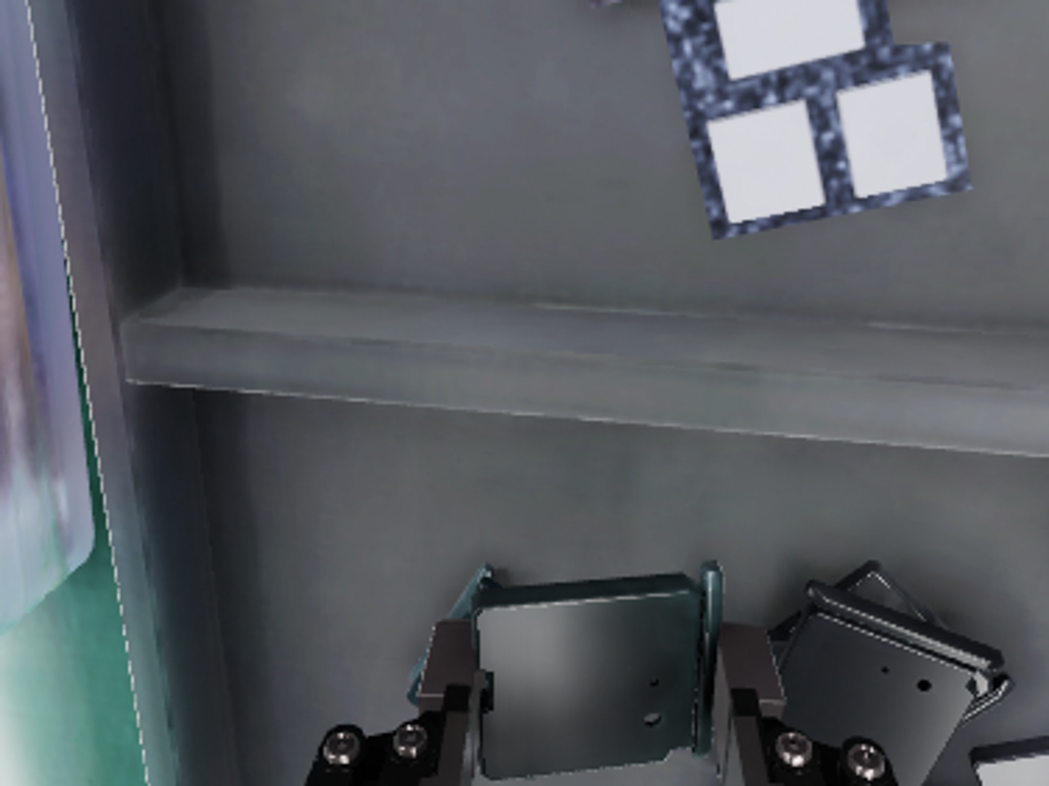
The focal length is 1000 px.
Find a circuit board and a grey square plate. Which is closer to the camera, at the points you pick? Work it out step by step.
Circuit board: at (824, 115), depth ≈ 18.5 cm
Grey square plate: at (598, 650), depth ≈ 16.3 cm
Comparison: 16.3 < 18.5
Closer to the camera: grey square plate
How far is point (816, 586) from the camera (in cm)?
20.5
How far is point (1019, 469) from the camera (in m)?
0.200
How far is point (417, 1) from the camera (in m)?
0.196
